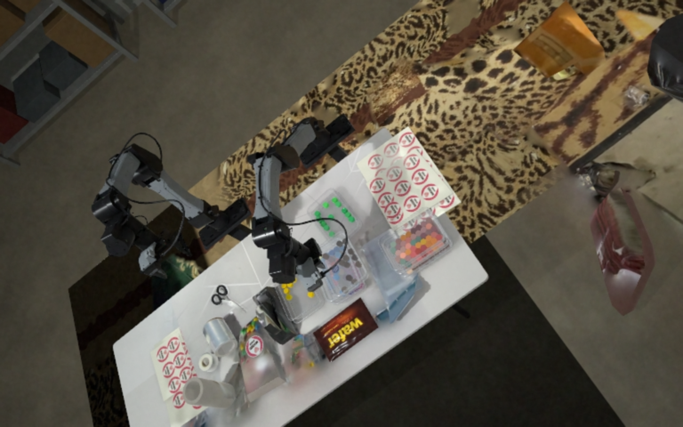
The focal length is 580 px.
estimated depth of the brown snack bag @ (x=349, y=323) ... 1.7 meters
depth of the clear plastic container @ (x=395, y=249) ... 1.6 meters
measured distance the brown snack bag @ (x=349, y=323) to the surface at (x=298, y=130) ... 0.6 meters
